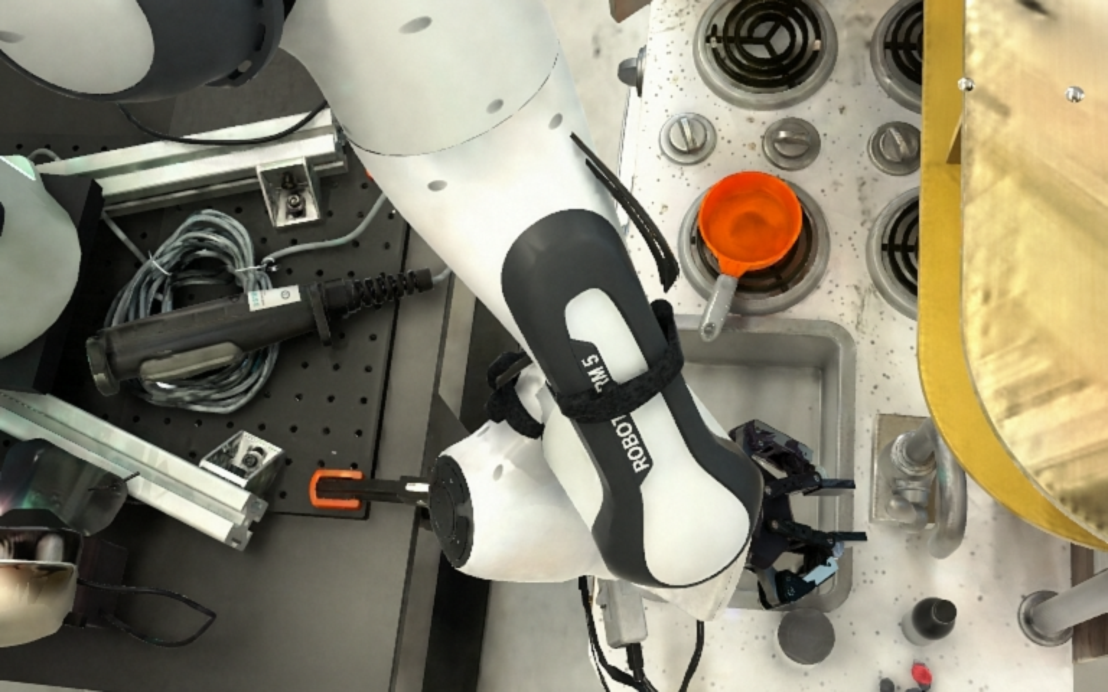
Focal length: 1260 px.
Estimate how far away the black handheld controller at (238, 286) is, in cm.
100.5
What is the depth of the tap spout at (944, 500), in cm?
88.4
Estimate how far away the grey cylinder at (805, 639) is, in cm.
91.2
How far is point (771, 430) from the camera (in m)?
0.932
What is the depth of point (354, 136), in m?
0.567
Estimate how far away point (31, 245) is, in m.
0.904
